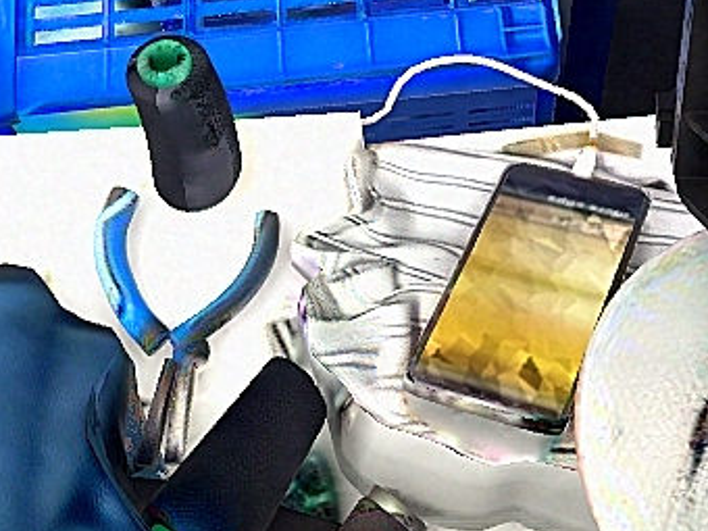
Depth ordering question: the point at x=184, y=171 in front of the point at x=53, y=452 relative to the camera? Return a boolean. -> false
Taking depth into account, what's the distance between the black thread cone at x=165, y=67 and the point at x=53, y=452? Report lengths in meters. Digits only. -> 0.191
What's the camera's distance to the point at x=323, y=107? Report lengths in meters. Digits only. -> 0.836
Distance of the blue handled pliers at x=140, y=321 from the lens? Report lengths in meters. Digits only. -> 0.630
Let me know the depth of the point at x=425, y=17. Report lengths in meters. Digits only. -> 0.809
Is the point at x=527, y=444 nearer to the camera than the point at x=669, y=117, or the other way round? -> point at x=669, y=117
In the actual world, the smartphone at x=536, y=271 is how far from the blue handled pliers at x=140, y=321? Report lengths in meters. Digits only. -> 0.195
the smartphone at x=536, y=271 further from lens than the point at x=702, y=434
Return a boolean. -> true
